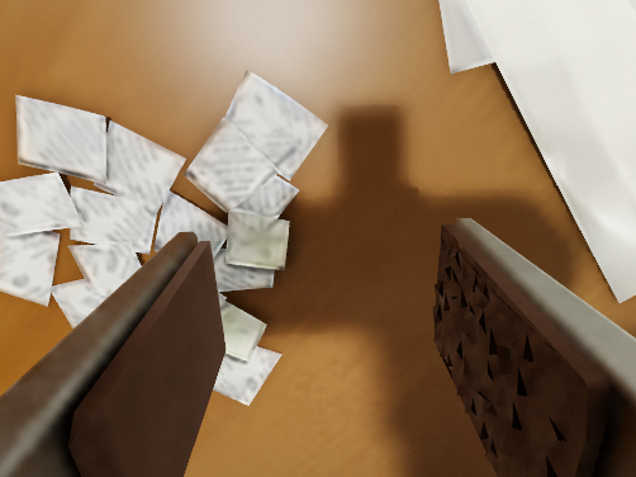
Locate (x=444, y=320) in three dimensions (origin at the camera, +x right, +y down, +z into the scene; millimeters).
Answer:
(23, 15, 81)

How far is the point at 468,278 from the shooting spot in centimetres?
6.8

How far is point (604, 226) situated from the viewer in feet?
0.672

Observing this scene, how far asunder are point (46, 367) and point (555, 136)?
7.96 inches

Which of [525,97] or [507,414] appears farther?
[525,97]

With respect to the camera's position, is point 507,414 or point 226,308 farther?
point 226,308

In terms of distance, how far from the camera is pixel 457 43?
181 mm

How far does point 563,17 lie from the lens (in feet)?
0.565

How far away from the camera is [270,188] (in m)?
0.198

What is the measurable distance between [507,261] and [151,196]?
173 mm

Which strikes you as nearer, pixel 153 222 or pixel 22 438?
pixel 22 438

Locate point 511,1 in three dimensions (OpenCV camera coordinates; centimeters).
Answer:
(7.2, -8.8, 17.0)

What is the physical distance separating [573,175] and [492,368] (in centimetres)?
16.9

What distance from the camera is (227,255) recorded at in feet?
0.679

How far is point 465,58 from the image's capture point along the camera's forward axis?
0.599ft

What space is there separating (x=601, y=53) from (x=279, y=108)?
12.9 centimetres

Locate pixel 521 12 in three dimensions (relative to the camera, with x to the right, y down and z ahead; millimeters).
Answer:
(77, -85, 171)

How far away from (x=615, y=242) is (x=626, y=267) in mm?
16

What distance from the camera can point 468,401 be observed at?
69 millimetres

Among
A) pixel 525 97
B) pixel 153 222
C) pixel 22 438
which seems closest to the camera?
pixel 22 438

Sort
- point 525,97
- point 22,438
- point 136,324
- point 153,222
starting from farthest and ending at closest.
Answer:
1. point 153,222
2. point 525,97
3. point 136,324
4. point 22,438

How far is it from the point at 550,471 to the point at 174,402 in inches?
1.78

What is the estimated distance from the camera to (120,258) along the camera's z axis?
20.6cm
